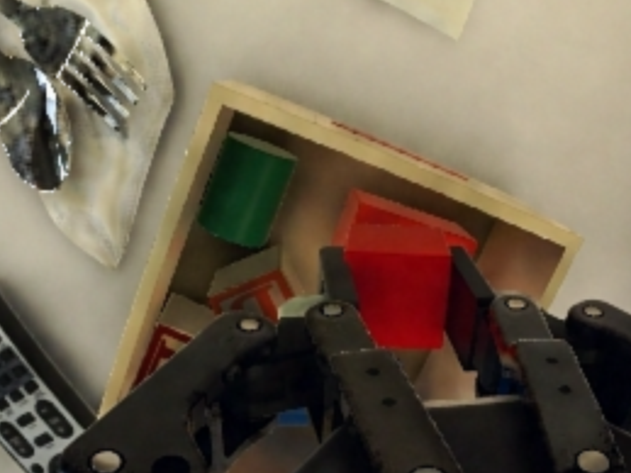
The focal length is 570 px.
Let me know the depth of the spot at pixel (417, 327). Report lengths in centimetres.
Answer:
~16.0 cm.
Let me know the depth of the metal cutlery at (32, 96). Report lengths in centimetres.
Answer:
~21.0 cm.
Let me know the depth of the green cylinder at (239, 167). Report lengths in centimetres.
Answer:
~19.6 cm.
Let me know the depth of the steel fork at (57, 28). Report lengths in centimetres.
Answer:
~20.2 cm.
